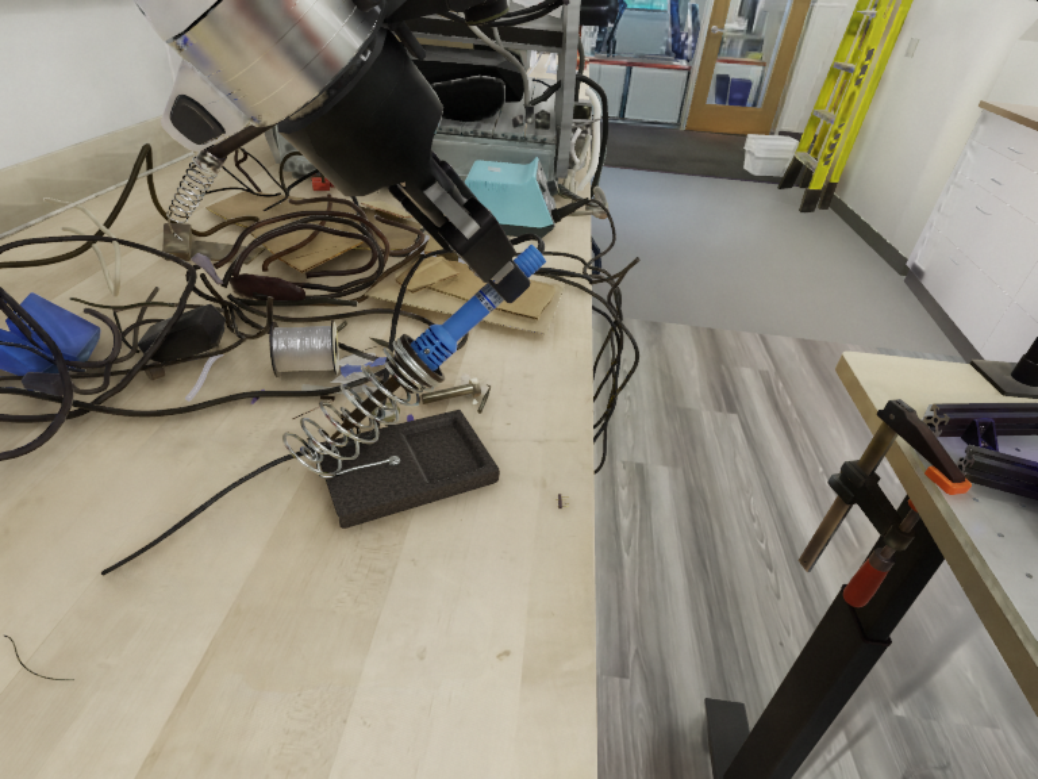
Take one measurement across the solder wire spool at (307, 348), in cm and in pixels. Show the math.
Real size ≈ 5.8 cm
Edges: (270, 349), (337, 348)
Size in the image = sqrt((337 - 270)^2 + (349 - 348)^2) = 67 px
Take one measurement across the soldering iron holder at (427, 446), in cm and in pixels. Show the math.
Real size ≈ 10.7 cm
Edges: (346, 384), (428, 503)
Size in the image = sqrt((428 - 346)^2 + (503 - 384)^2) = 145 px
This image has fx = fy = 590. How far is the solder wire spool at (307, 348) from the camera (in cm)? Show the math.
Depth = focal length * real size / size in the image = 590 * 5.8 / 67 = 51.1 cm
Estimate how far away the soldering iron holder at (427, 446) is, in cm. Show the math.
Depth = focal length * real size / size in the image = 590 * 10.7 / 145 = 43.5 cm
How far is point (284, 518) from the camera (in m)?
0.425
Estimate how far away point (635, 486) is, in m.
1.809
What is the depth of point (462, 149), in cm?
98.4
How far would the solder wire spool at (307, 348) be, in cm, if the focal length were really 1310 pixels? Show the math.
Depth = focal length * real size / size in the image = 1310 * 5.8 / 67 = 113.4 cm
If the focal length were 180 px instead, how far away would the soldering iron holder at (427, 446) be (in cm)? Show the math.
Depth = focal length * real size / size in the image = 180 * 10.7 / 145 = 13.3 cm
